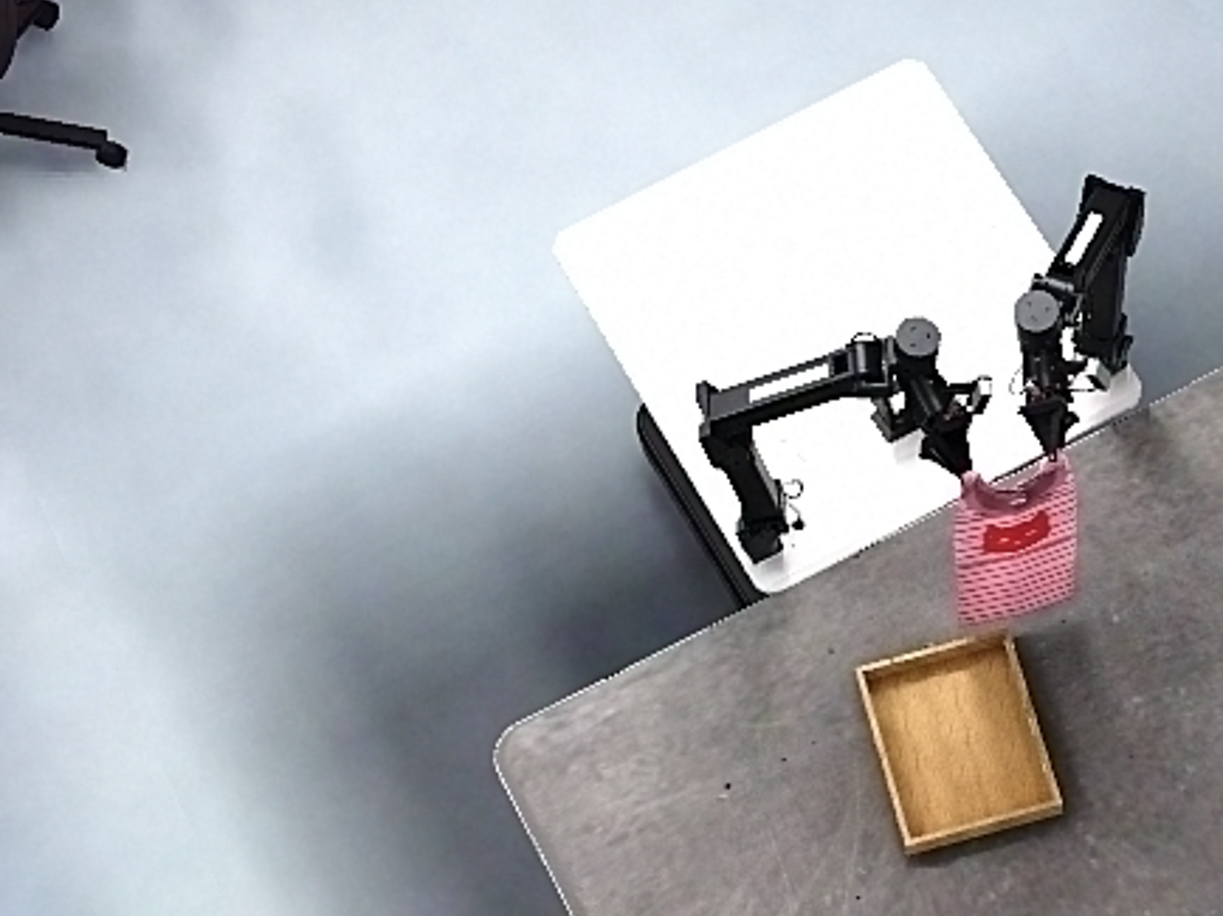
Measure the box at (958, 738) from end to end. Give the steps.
Physical size: about 30.3 cm
Endpoints: (931, 643), (986, 834)
Size in the image = sqrt((986 - 931)^2 + (834 - 643)^2) = 199 px
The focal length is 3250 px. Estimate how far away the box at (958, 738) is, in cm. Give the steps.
Depth = focal length * physical size / size in the image = 3250 * 30.3 / 199 = 494.8 cm
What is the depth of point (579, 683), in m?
5.628
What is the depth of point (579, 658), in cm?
564.9
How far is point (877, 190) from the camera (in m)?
5.115
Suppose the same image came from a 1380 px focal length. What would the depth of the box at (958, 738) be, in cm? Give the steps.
Depth = focal length * physical size / size in the image = 1380 * 30.3 / 199 = 210.1 cm
